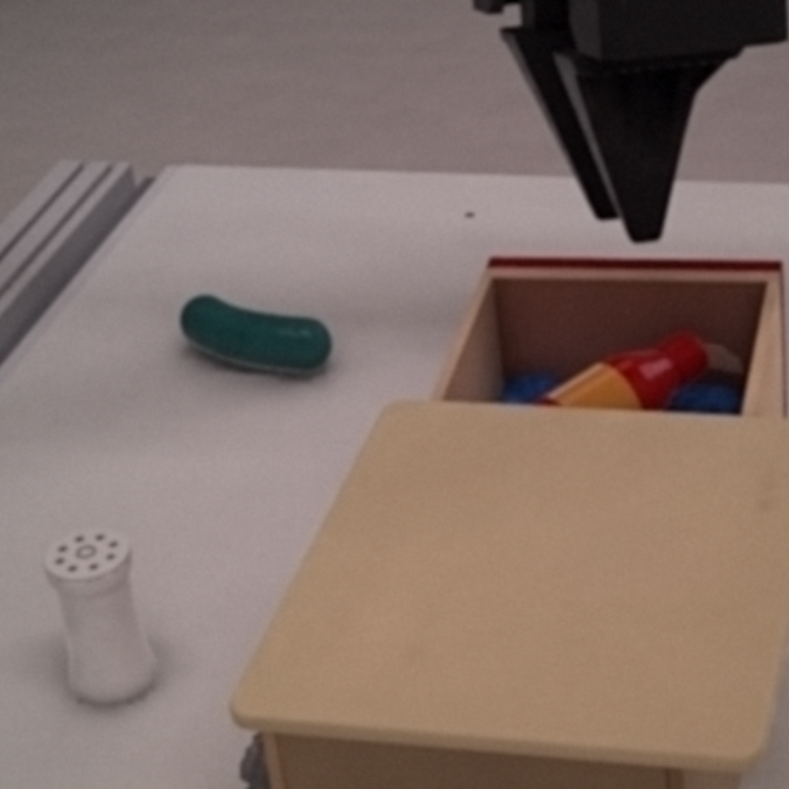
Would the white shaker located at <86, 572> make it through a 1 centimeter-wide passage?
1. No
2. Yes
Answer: 1
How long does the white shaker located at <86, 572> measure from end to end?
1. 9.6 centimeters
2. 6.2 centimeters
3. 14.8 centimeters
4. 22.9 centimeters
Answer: 2
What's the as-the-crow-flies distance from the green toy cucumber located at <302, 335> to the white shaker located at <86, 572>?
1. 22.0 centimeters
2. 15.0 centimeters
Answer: 1
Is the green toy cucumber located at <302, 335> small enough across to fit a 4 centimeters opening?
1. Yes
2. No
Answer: 1
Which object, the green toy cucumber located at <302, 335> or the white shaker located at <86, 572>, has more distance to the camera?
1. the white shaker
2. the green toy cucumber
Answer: 2
